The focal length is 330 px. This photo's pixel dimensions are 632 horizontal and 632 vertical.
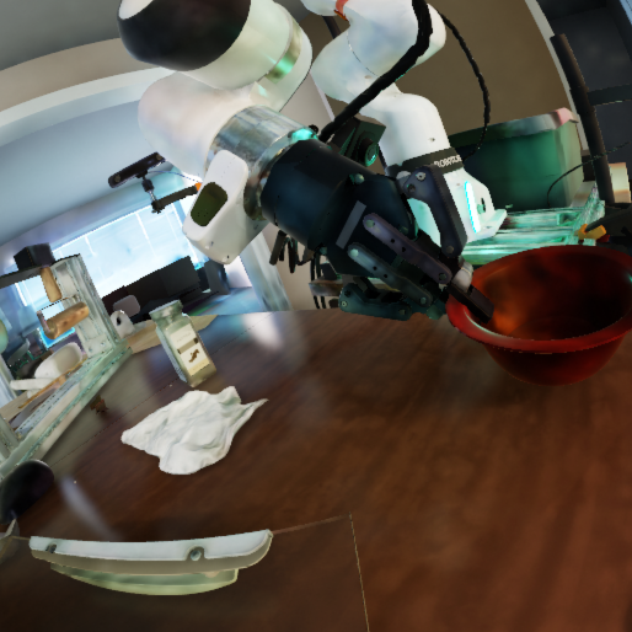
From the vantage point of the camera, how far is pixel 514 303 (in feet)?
0.754

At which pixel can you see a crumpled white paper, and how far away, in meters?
[167, 429], 0.288 meters

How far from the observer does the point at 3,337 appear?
359mm

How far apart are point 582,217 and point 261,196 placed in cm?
47.0

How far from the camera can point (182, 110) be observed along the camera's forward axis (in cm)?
21.3

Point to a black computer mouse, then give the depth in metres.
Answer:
(12, 494), 0.205 metres

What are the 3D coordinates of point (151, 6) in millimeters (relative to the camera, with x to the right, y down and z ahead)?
(-89, -180, 113)

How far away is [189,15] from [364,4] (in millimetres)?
353

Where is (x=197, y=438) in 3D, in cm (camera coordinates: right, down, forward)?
(-10.2, 10.8, 26.2)

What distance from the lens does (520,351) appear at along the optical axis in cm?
13.5

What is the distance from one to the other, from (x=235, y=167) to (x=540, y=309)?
0.830 ft

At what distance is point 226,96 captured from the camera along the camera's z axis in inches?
8.66

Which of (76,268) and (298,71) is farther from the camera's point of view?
(76,268)

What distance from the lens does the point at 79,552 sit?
0.121 meters

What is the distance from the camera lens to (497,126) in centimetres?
44.0

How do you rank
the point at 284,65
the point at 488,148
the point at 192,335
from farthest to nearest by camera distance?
1. the point at 488,148
2. the point at 192,335
3. the point at 284,65

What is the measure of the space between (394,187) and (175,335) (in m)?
0.300

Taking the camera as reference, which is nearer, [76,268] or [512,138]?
[512,138]

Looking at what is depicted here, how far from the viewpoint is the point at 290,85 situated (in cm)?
23.9
